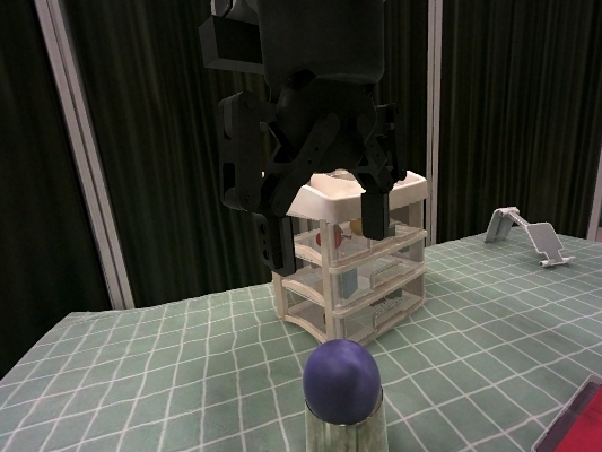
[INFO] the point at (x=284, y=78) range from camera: 0.17 m
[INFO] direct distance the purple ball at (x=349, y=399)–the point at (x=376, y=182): 0.16 m
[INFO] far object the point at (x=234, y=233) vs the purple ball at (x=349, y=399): The point at (x=234, y=233)
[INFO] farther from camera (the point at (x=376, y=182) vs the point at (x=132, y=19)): The point at (x=132, y=19)
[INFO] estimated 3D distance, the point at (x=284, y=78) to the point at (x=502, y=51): 1.15 m
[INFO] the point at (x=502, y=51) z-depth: 0.95 m
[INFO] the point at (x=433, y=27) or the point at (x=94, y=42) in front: The point at (x=94, y=42)
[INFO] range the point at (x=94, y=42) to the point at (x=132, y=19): 0.09 m
